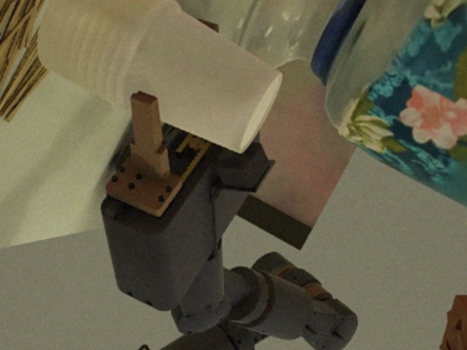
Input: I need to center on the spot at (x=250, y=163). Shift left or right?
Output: Right.
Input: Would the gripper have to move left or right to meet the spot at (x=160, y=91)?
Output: Left.
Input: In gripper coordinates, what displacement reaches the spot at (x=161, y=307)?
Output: 1.0 inches to the left, 9.9 inches down, 10.3 inches forward.
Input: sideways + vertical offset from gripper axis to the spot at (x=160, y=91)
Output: 0.9 inches to the left, 3.5 inches down.
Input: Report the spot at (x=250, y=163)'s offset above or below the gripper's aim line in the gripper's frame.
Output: 5.7 inches down.
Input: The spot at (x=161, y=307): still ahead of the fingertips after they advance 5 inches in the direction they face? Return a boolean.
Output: True
